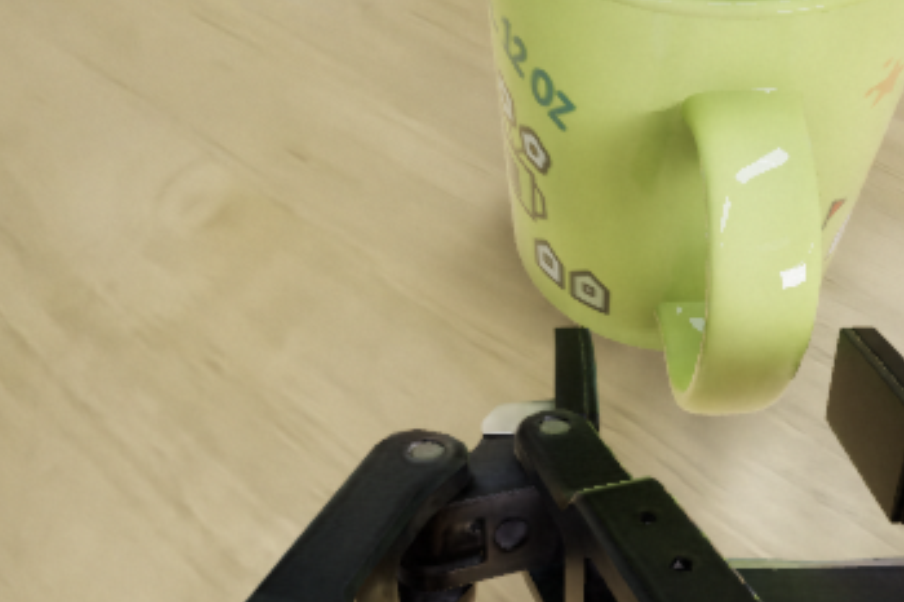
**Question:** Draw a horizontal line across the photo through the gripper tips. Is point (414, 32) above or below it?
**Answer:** above

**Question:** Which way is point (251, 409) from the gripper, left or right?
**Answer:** left

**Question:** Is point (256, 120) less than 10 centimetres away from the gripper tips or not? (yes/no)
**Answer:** no

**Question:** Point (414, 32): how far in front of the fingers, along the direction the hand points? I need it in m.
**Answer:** 0.132

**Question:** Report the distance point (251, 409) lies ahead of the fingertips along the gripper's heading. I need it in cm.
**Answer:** 1.9

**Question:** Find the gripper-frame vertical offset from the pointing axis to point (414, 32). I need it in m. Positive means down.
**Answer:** -0.054

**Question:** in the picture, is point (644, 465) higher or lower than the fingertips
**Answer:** lower

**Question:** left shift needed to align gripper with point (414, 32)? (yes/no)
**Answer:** yes

